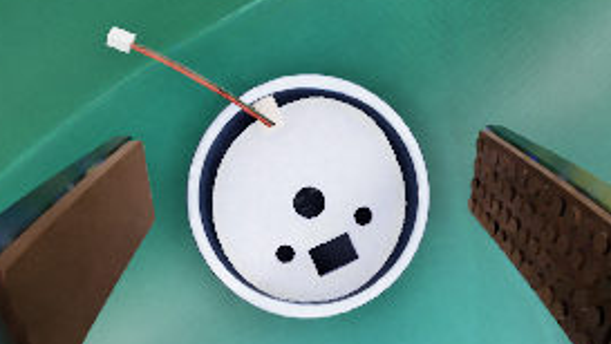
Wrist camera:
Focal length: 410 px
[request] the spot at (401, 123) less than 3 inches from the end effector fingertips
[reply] yes
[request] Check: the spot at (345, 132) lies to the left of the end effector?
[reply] no
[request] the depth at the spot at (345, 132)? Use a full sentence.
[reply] Judging by eye, the spot at (345, 132) is 4.4 inches from the camera.
